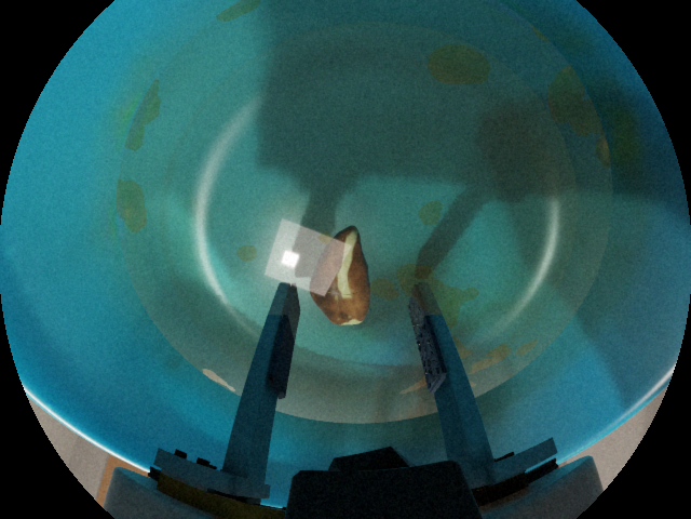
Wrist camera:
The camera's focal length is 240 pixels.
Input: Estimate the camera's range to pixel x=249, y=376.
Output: 7.3 cm
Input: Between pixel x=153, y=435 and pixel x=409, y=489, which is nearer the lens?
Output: pixel x=409, y=489
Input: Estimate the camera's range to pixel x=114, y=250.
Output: 7.7 cm
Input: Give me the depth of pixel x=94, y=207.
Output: 5.7 cm
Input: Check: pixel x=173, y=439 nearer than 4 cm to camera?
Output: no
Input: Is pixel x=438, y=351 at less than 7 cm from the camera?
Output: no
